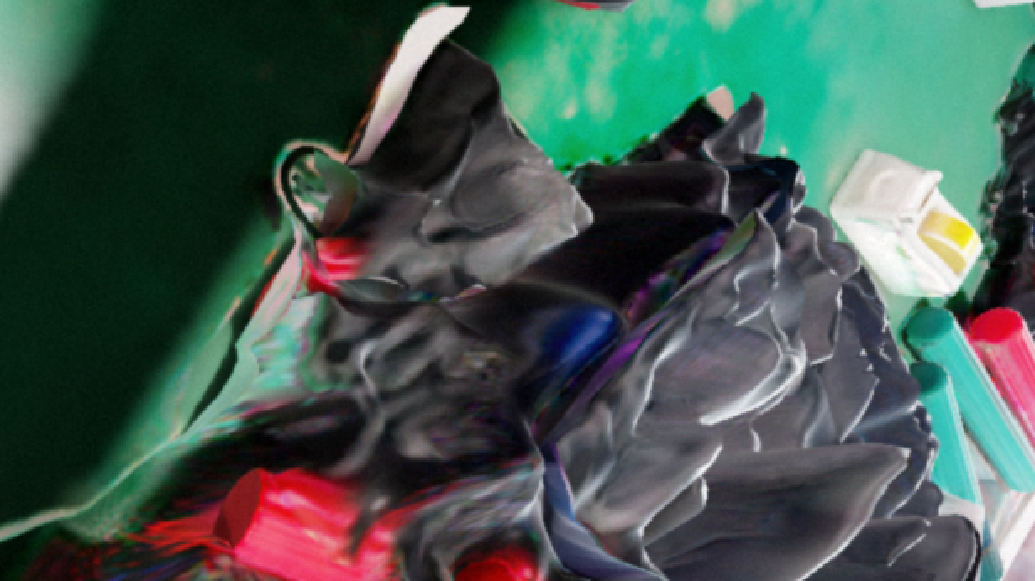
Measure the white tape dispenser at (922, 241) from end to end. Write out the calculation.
Physical span ≈ 12.2 cm
Edges: (858, 158), (959, 288)
Span in pixels = sqrt((959 - 858)^2 + (288 - 158)^2) = 165 px
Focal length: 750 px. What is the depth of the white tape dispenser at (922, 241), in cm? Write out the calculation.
Depth = focal length * physical span / span in pixels = 750 * 12.2 / 165 = 55.5 cm
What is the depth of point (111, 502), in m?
0.338
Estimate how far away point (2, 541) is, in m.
0.315
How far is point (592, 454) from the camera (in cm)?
26.9
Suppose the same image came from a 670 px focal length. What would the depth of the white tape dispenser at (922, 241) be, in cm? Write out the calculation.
Depth = focal length * physical span / span in pixels = 670 * 12.2 / 165 = 49.5 cm
